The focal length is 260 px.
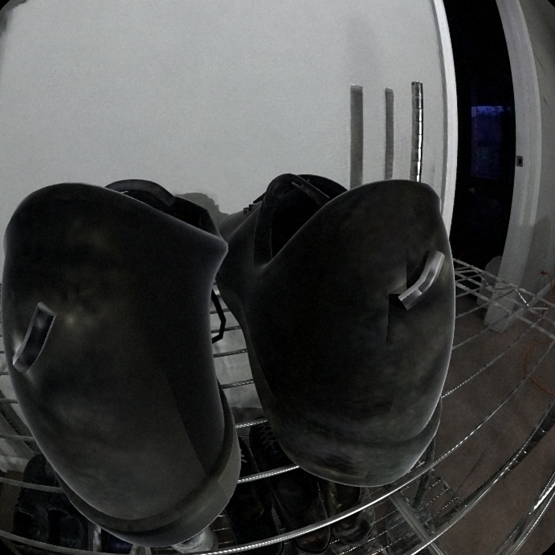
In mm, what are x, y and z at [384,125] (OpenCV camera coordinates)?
(205, -291, 423)

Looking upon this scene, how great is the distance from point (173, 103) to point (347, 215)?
36.4cm

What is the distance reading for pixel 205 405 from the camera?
6.8cm

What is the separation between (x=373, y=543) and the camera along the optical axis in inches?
11.99

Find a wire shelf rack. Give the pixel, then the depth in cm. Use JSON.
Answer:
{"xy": [413, 520], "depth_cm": 6.3}

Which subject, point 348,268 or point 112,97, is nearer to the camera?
point 348,268

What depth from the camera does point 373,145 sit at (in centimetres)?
43.1

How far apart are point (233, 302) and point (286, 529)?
44.4cm

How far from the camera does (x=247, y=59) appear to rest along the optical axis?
306 mm

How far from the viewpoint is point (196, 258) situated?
7.1 cm

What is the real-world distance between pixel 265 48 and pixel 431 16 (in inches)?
19.96

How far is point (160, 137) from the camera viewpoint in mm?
312

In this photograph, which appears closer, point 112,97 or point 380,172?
point 112,97

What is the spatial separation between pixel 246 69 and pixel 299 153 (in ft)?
0.536

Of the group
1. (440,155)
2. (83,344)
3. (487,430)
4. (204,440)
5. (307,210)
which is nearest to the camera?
(83,344)

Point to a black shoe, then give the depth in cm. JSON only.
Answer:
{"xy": [159, 397], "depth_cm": 5.2}

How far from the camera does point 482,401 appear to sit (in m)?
0.703

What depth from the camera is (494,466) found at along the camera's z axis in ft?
1.483

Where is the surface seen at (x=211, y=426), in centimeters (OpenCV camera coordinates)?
(-2.0, 4.5, 7.0)
